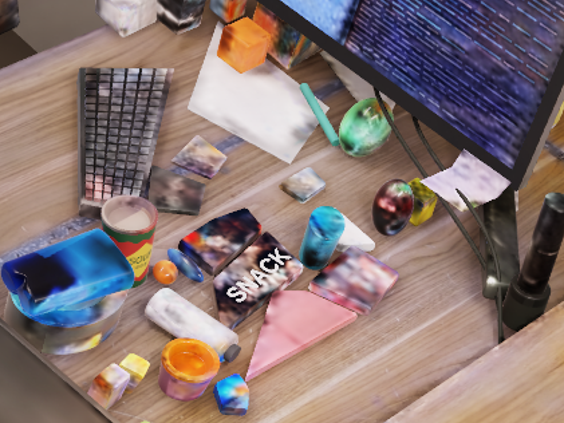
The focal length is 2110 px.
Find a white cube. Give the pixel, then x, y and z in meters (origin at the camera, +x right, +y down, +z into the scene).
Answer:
(117, 6), at (-0.213, -0.266, 2.734)

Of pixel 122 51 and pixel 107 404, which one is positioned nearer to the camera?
pixel 107 404

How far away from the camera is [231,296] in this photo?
2414mm

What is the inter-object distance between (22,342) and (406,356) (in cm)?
52.3

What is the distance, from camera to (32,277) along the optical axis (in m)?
2.267

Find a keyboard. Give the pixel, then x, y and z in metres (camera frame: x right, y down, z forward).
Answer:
(113, 110), at (-0.208, -0.124, 2.598)

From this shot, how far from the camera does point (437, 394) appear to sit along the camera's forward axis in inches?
87.60

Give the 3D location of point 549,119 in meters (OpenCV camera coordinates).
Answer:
(0.309, -0.106, 2.426)

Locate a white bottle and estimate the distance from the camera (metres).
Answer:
[225, 340], 2.335 metres

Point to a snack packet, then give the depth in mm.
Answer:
[272, 257], 2478 mm

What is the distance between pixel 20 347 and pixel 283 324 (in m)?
0.407

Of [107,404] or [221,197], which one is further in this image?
[221,197]

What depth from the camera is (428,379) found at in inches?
94.83

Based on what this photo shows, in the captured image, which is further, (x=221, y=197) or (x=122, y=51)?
(x=122, y=51)

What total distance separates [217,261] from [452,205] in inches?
13.97

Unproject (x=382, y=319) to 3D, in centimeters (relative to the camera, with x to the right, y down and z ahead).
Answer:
(11.8, 12.6, 246.7)

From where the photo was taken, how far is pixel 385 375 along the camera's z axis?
2398mm

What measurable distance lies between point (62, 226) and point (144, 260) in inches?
5.11

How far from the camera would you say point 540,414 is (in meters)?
2.237

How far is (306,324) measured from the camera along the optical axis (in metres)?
2.416

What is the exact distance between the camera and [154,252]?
2.465 metres
